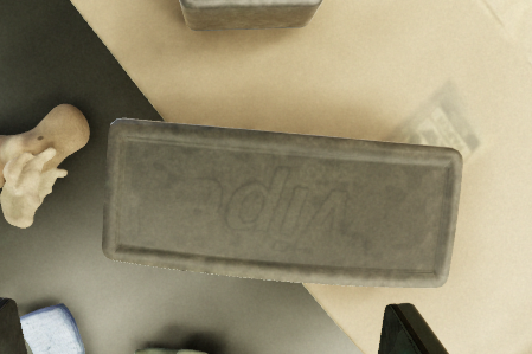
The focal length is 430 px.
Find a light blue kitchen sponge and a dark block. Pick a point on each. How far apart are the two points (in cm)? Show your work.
Light blue kitchen sponge: pixel (56, 338), depth ≈ 40.0 cm
Dark block: pixel (282, 178), depth ≈ 14.1 cm
Gap across the image ≈ 29.1 cm
Depth gap = 40.0 - 14.1 = 25.9 cm
Distance = √(gap across the image² + depth gap²) = √(29.1² + 25.9²) = 39.0 cm
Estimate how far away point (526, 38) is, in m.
0.17
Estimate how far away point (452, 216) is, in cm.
13.6
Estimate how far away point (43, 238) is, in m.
0.43
